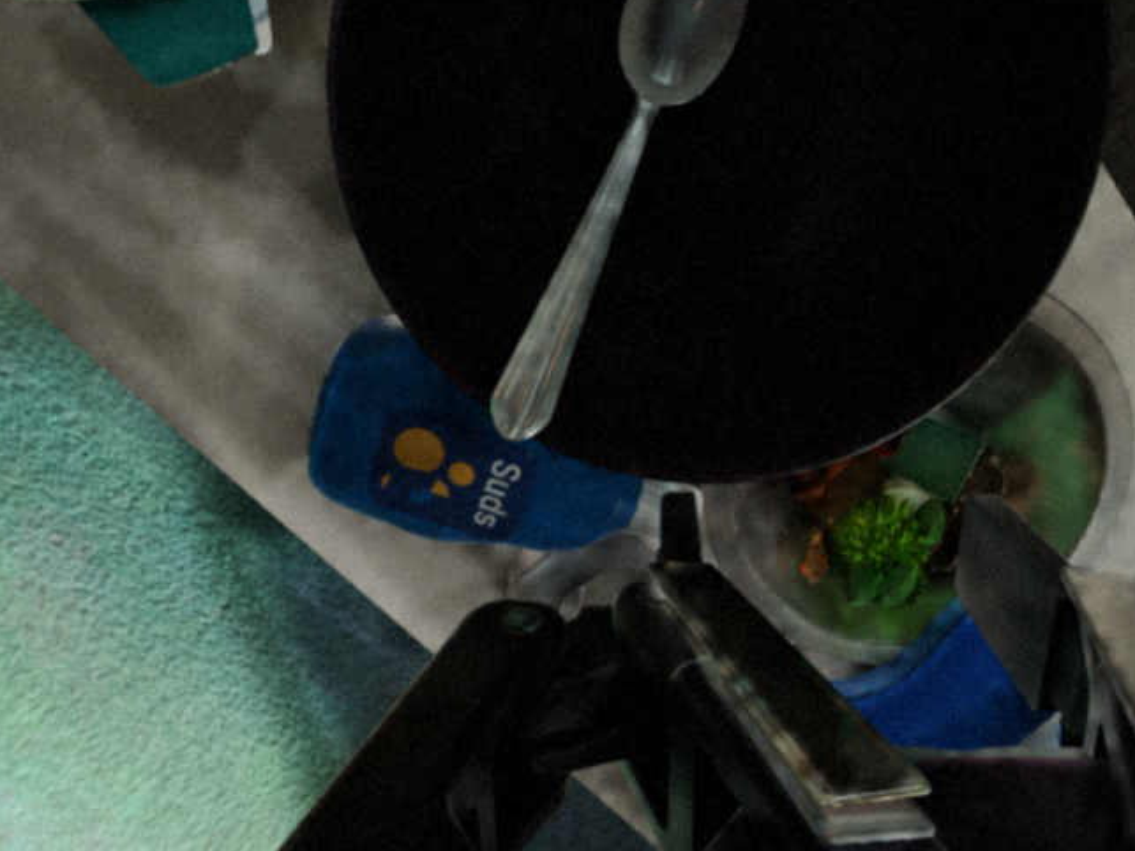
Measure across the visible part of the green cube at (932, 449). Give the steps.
Physical size ≈ 3.0 cm
Endpoints: (905, 435), (972, 469)
Size in pixels = √((972 - 905)² + (469 - 435)²) = 75 px
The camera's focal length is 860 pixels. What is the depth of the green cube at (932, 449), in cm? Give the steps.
Depth = focal length · physical size / size in pixels = 860 · 3.0 / 75 = 34.4 cm
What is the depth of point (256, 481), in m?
0.306
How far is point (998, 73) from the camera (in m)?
0.220
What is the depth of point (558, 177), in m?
0.245
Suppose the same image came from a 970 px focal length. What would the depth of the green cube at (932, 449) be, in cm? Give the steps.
Depth = focal length · physical size / size in pixels = 970 · 3.0 / 75 = 38.8 cm
